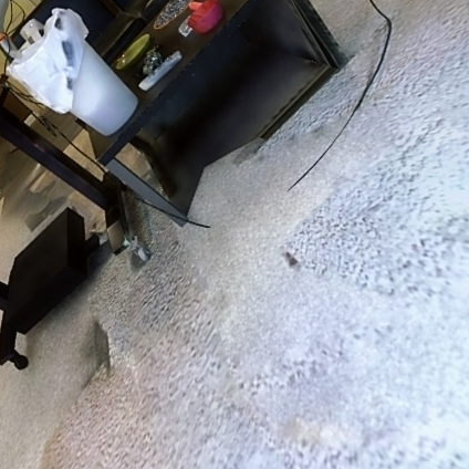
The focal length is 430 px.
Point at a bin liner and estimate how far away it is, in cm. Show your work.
Location: (60, 79)
Edges: (33, 96), (86, 28)
Span in the image = √((86 − 33)² + (96 − 28)²) = 86 px
Actual span ≈ 24.9 cm
Depth = focal length × actual span ÷ span in the image = 430 × 24.9 ÷ 86 = 124.5 cm
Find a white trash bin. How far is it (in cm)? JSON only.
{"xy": [107, 102], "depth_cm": 127.9}
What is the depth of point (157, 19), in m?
1.836
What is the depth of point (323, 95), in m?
1.407
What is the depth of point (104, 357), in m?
1.371
